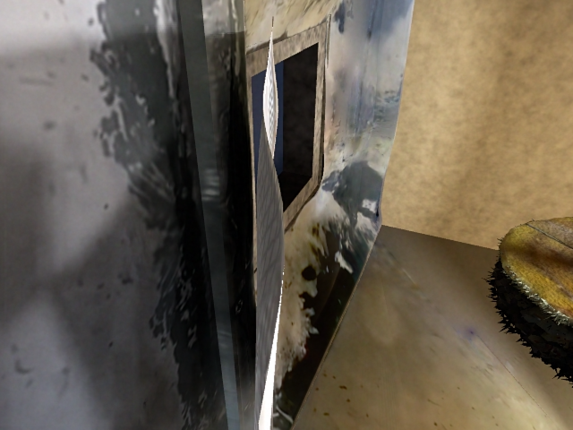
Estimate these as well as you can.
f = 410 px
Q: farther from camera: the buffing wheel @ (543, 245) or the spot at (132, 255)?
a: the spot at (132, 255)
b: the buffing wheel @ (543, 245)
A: b
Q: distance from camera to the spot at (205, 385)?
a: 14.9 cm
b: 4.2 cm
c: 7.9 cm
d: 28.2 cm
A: a
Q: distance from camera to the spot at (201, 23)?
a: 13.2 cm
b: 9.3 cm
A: b
